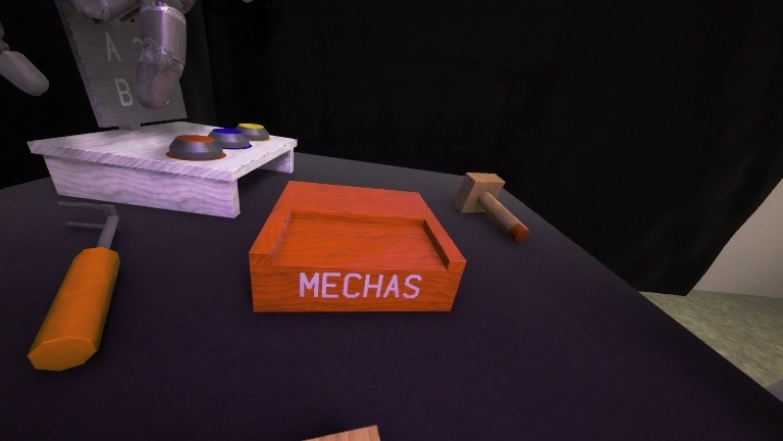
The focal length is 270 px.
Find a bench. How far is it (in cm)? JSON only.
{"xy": [89, 163], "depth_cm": 24.4}
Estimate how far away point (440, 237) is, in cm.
20.2
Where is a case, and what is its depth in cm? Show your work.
Position in the image: (319, 241)
Edges: (251, 246), (455, 245)
Span in the image = sqrt((455 - 251)^2 + (246 - 245)^2) = 204 px
Real span ≈ 13.2 cm
Distance = focal length * real span / span in the image = 270 * 13.2 / 204 = 17.5 cm
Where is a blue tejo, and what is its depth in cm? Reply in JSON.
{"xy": [241, 140], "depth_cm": 31.5}
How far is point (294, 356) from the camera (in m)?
0.14
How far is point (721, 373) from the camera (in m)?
0.18
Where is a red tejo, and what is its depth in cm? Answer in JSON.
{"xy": [200, 148], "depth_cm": 25.6}
